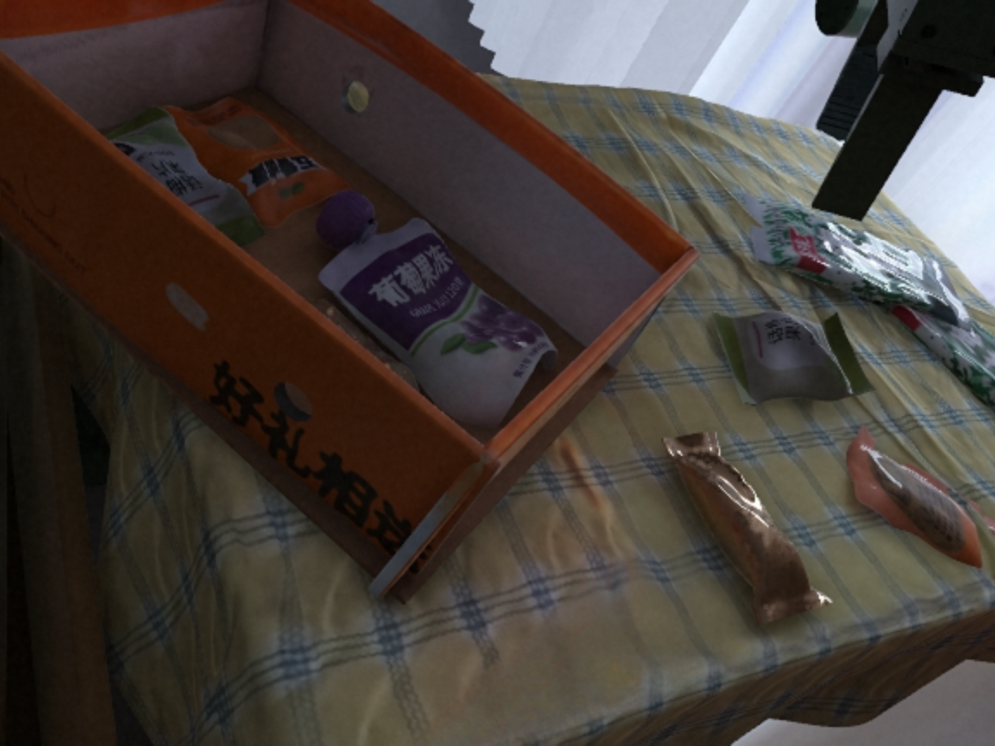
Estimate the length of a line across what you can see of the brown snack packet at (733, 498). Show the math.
True size ≈ 8.5 cm
Endpoints: (699, 433), (795, 614)
Size in the image = √((795 − 699)² + (614 − 433)²) = 205 px
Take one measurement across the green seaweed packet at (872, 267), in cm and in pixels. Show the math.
True size ≈ 14.7 cm
Endpoints: (751, 225), (958, 297)
Size in the image = √((958 − 751)² + (297 − 225)²) = 219 px
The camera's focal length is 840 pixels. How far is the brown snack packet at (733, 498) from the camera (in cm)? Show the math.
Distance from the camera = focal length × true size ÷ size in the image = 840 × 8.5 ÷ 205 = 34.8 cm
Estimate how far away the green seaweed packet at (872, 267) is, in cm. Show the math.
Distance from the camera = focal length × true size ÷ size in the image = 840 × 14.7 ÷ 219 = 56.4 cm
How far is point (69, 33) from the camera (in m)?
0.337
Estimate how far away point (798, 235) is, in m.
0.552
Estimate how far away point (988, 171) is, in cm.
86.8
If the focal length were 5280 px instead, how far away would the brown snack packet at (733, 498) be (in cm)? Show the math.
Distance from the camera = focal length × true size ÷ size in the image = 5280 × 8.5 ÷ 205 = 218.9 cm
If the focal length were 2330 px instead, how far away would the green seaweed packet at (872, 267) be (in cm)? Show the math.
Distance from the camera = focal length × true size ÷ size in the image = 2330 × 14.7 ÷ 219 = 156.4 cm
